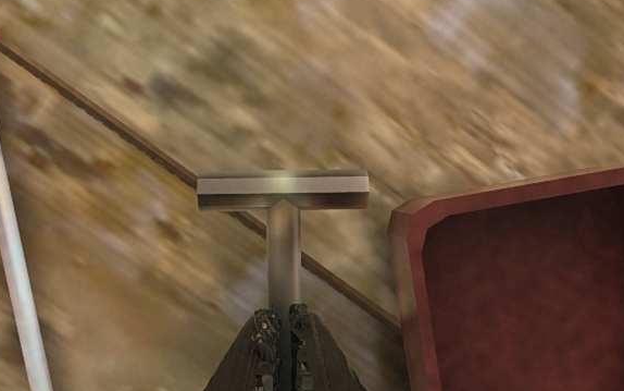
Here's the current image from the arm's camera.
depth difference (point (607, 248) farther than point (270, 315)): 0.10 meters.
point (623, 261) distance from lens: 0.19 meters.
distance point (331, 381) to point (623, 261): 0.15 meters.
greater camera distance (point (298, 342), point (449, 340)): Point (449, 340).
